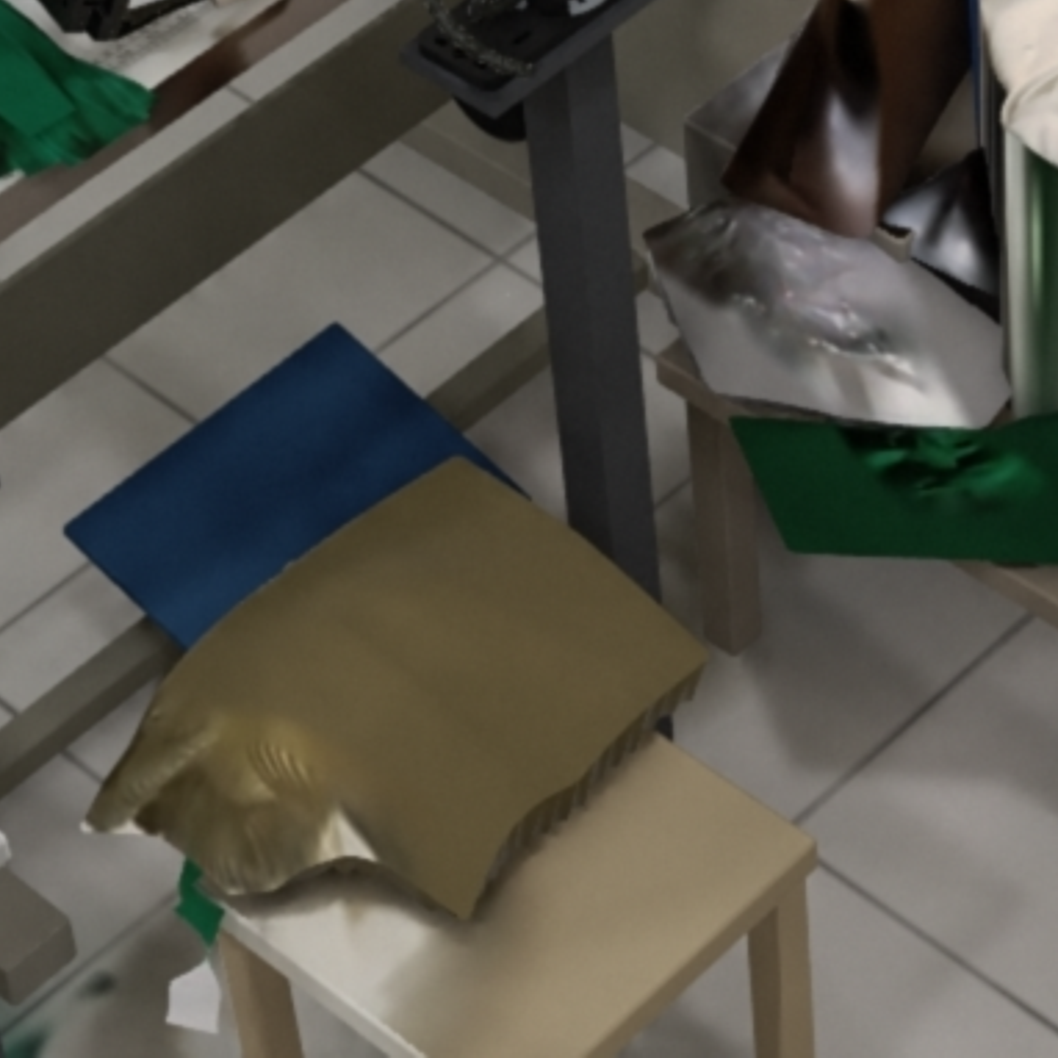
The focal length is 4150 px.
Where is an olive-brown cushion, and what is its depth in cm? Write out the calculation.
Location: (519, 685)
Edges: (221, 887), (581, 536)
Size in pixels = sqrt((581 - 221)^2 + (887 - 536)^2) = 503 px
Physical size: about 35.0 cm
Depth = focal length * physical size / size in pixels = 4150 * 35.0 / 503 = 288.8 cm
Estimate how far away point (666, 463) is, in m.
3.413
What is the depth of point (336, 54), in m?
3.336
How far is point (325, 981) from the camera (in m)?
2.634
